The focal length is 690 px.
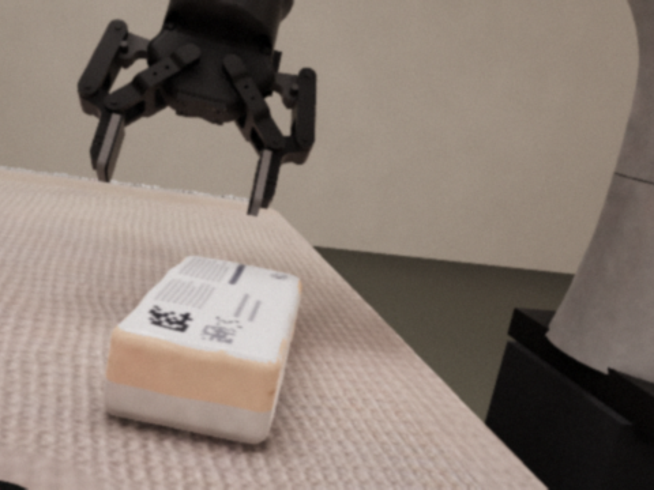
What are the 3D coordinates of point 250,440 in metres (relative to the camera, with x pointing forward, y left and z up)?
(0.316, 0.036, -0.090)

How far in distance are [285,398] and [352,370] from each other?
0.066 m

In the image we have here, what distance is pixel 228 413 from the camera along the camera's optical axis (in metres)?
0.313

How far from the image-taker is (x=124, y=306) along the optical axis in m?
0.456

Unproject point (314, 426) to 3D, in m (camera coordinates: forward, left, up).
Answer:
(0.350, 0.007, -0.092)

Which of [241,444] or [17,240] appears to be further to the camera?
[17,240]

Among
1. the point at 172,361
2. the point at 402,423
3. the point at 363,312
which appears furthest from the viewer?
the point at 363,312

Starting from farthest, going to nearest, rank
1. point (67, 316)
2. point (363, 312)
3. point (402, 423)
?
point (363, 312), point (67, 316), point (402, 423)

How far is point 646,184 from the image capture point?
505 millimetres

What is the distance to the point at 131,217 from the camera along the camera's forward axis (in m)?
0.691

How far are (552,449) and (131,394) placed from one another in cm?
36.1

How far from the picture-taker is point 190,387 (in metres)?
0.310

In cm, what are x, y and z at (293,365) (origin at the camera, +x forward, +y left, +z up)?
(41.9, 2.0, -7.3)

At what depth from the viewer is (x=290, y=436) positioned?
33.7 centimetres

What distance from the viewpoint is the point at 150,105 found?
43.4 cm

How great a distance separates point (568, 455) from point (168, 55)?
406 millimetres

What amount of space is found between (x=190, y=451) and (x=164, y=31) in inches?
10.56

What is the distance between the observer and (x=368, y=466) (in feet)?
1.065

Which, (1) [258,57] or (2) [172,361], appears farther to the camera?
(1) [258,57]

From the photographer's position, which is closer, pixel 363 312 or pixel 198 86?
pixel 198 86

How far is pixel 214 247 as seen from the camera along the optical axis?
2.110 ft

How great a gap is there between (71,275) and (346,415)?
0.241 meters

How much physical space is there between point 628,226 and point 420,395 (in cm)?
21.8
